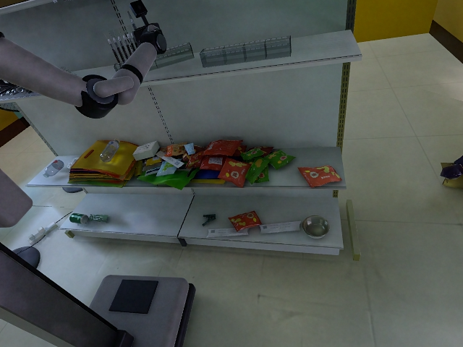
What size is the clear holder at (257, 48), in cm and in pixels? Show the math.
Real size ≈ 30.4 cm
Edge pixels: (201, 59), (290, 45)
Size in the image = √((290 − 201)² + (59 − 45)²) = 90 px
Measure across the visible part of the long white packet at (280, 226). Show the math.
Real size ≈ 20.7 cm
Edge pixels: (261, 229), (299, 225)
Size in the image = √((299 − 261)² + (229 − 225)²) = 38 px
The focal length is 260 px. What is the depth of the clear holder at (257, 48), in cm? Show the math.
Depth = focal length × real size / size in the image = 260 × 30.4 / 90 = 87.8 cm
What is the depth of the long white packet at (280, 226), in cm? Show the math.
Depth = focal length × real size / size in the image = 260 × 20.7 / 38 = 141.6 cm
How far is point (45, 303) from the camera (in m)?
0.754
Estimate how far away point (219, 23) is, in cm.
101.8
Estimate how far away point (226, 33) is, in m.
1.038
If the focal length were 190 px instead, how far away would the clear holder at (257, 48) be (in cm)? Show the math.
Depth = focal length × real size / size in the image = 190 × 30.4 / 90 = 64.2 cm
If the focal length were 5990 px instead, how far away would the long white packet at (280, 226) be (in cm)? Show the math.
Depth = focal length × real size / size in the image = 5990 × 20.7 / 38 = 3263.0 cm
